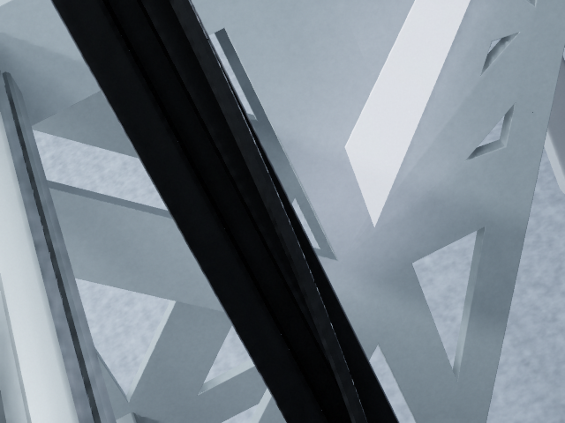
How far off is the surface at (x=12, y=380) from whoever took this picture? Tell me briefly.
Somewhere near 42.6cm.
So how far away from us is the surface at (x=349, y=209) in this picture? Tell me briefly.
Approximately 69.9cm.
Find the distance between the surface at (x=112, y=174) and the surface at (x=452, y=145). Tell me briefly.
approx 126.4cm
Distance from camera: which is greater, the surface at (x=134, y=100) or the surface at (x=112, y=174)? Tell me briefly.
The surface at (x=112, y=174), it's more distant.
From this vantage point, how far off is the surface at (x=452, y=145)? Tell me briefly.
The depth is 69.7cm.
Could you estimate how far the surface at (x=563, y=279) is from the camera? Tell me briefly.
Its depth is about 144.1cm.
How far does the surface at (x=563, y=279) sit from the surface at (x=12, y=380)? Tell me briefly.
The distance is about 107.6cm.
